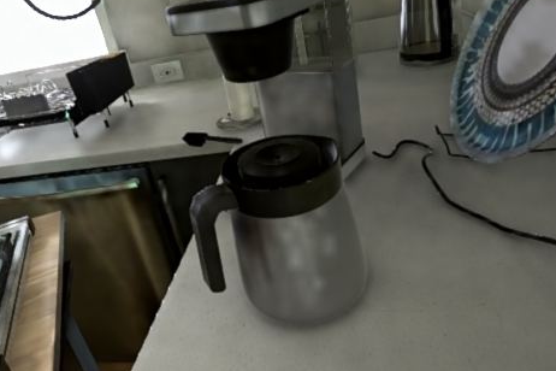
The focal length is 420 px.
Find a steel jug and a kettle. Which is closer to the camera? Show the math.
Steel jug: at (311, 255), depth ≈ 43.4 cm
Kettle: at (430, 4), depth ≈ 114.3 cm
Comparison: 43.4 < 114.3
Answer: steel jug
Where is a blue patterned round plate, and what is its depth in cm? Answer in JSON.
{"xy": [501, 95], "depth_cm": 68.6}
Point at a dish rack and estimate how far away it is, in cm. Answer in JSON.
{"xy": [35, 112], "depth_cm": 126.9}
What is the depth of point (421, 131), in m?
0.840
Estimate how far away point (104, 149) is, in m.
1.136
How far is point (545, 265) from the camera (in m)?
0.474
